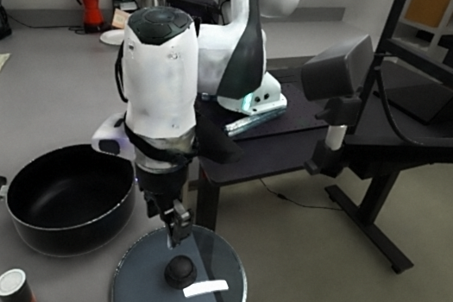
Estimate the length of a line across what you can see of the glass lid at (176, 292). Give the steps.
True size ≈ 24.1 cm
Edges: (111, 292), (246, 292)
Apparent size = 246 - 111 = 135 px
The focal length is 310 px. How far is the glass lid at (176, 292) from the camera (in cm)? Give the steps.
Distance from the camera = focal length · true size / apparent size = 310 · 24.1 / 135 = 55.3 cm
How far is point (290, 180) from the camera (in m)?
2.16
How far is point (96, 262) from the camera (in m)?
0.60
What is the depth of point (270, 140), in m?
0.92
